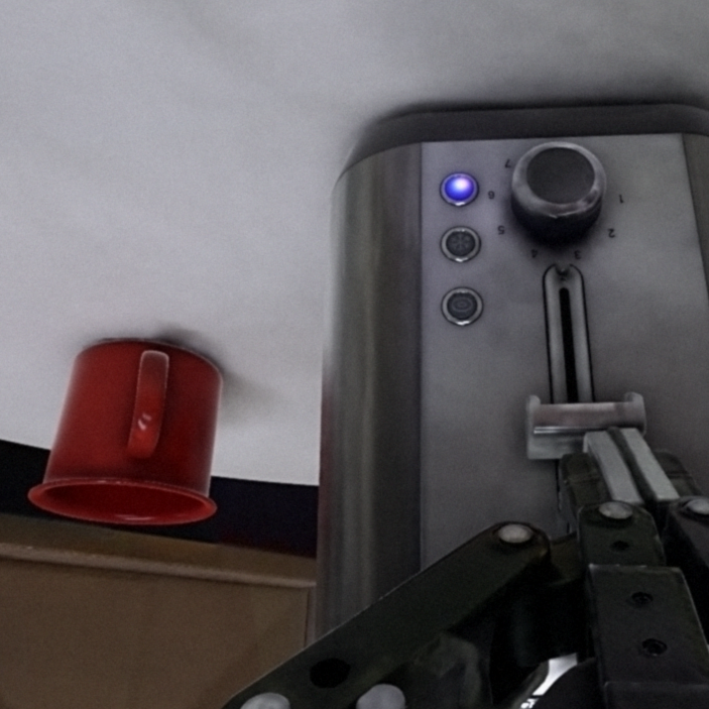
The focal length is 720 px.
- Up-down offset from the TCP line to the surface at column 404, row 502, per the wrist camera, in inches?
= down: 0.6
- Side of the red mug at pixel column 147, row 419 with respect to the end effector: left or right?
= left
- How far must I translate sideways so my jaws align with the surface at column 404, row 502, in inches?
= left: 1.9
- vertical distance from gripper axis to the surface at column 274, row 53 (tool frame), in inches?
= up: 3.9
- What is the lateral distance, with direction, from the gripper tips to the surface at column 274, row 53, in inches?
= left: 3.6
